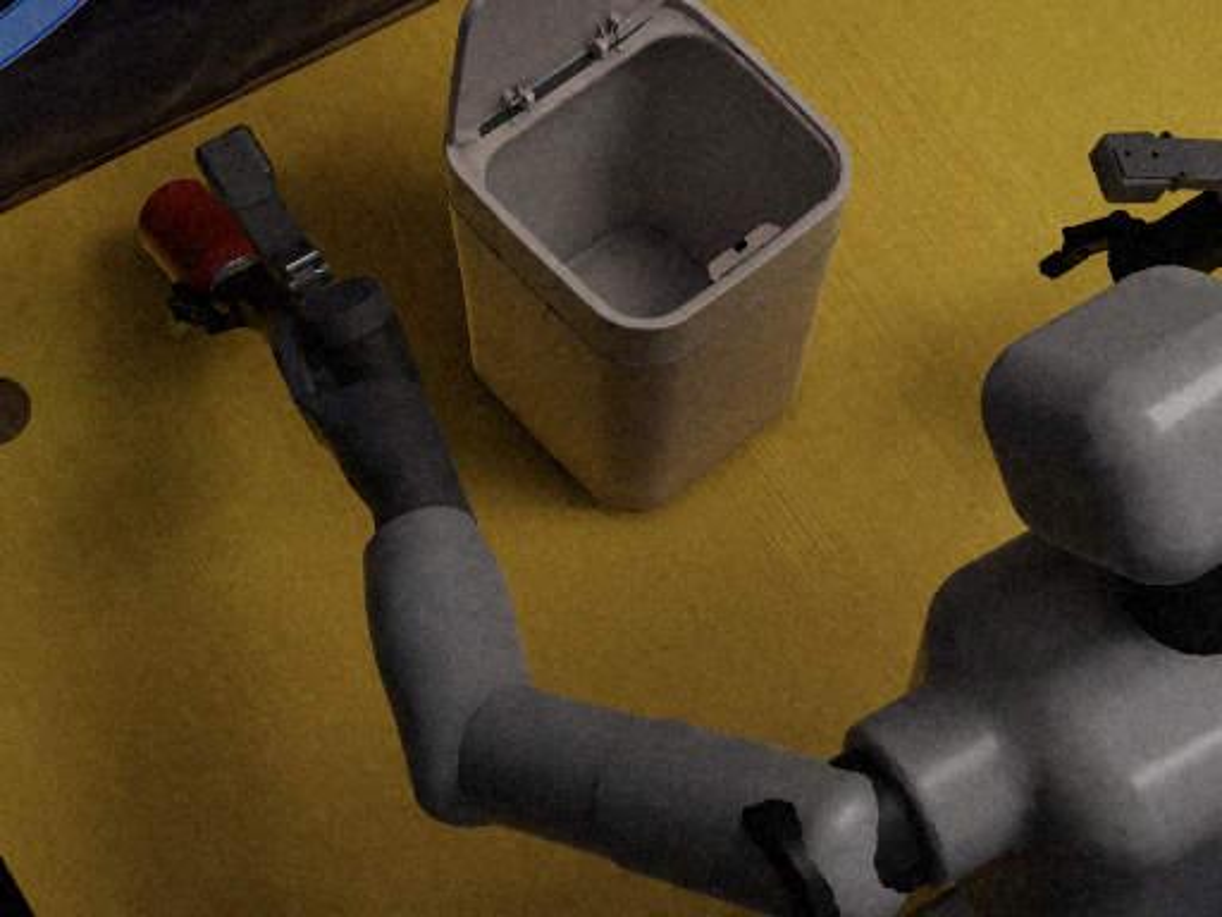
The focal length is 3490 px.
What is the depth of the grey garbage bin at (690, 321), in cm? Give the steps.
True span ≈ 25.8 cm
Edges: (458, 256), (832, 256)
Apparent span = 832 - 458 = 374 px
Distance from the camera = focal length × true span / apparent span = 3490 × 25.8 / 374 = 240.8 cm
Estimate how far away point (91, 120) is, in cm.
254.0
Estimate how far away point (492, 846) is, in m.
2.408
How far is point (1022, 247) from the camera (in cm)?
265.0
